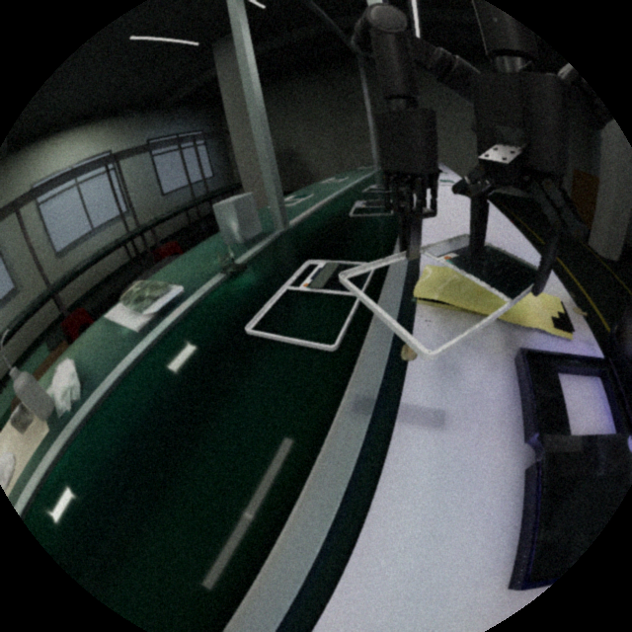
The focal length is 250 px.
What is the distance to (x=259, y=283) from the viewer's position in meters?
0.563

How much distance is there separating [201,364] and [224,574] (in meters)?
0.312

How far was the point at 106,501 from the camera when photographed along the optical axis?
0.580 feet

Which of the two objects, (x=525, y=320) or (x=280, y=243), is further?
(x=280, y=243)

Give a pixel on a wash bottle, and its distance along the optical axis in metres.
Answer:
[50, 405], 0.288 metres

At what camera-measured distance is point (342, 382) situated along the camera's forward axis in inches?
12.13

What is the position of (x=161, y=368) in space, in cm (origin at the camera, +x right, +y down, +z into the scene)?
(-27.9, 9.5, 37.9)

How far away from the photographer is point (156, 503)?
189mm

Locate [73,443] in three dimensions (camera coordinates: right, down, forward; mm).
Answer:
(-436, 230, 244)

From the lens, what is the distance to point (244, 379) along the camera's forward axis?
1.105 feet

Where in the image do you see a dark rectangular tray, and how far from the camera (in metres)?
(546, 383), 0.201 metres

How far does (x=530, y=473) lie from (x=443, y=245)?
1.109ft

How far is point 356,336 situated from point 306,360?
0.283 feet

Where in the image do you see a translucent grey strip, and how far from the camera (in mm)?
[409, 415], 241 mm

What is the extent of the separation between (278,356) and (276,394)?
0.226ft

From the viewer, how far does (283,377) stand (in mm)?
330

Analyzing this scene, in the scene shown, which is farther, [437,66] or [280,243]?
[280,243]

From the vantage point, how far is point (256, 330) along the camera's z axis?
42.4 cm

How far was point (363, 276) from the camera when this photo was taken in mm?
495
